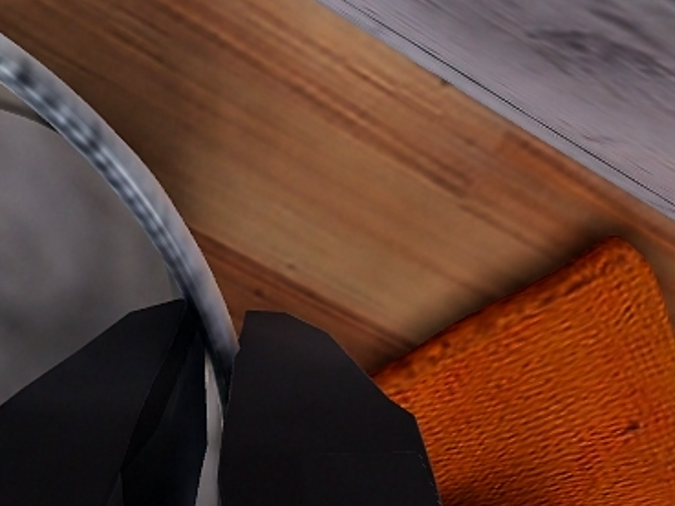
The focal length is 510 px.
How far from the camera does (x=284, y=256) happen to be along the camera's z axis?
108mm

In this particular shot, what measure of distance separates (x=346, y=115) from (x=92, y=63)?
50 millimetres

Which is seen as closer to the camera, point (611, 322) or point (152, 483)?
point (152, 483)

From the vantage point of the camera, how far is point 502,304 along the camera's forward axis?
0.369ft

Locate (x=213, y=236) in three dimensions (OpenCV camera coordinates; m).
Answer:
(-0.026, -0.004, 0.104)

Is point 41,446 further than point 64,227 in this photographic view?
No

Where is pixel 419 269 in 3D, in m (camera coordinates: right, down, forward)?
(0.017, 0.003, 0.113)

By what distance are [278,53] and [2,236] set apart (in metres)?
0.067

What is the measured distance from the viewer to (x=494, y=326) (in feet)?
0.365

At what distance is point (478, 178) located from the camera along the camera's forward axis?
108 mm

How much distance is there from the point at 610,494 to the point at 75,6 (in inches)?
6.14

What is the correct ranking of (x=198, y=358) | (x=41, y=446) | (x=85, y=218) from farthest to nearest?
(x=85, y=218)
(x=198, y=358)
(x=41, y=446)

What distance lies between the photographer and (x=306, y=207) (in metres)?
0.105

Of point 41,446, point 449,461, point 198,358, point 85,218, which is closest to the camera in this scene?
point 41,446

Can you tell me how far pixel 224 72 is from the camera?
0.095 metres

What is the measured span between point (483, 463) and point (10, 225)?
0.378 ft

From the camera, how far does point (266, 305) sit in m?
0.111

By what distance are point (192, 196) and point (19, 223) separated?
1.41 inches

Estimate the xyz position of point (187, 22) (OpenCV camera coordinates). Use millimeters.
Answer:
(-28, -43, 91)

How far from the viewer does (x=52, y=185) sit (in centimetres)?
9.5

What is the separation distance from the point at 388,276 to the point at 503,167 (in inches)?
1.28

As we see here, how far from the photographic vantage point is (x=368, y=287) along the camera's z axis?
4.44 inches

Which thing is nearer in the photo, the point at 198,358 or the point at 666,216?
the point at 198,358
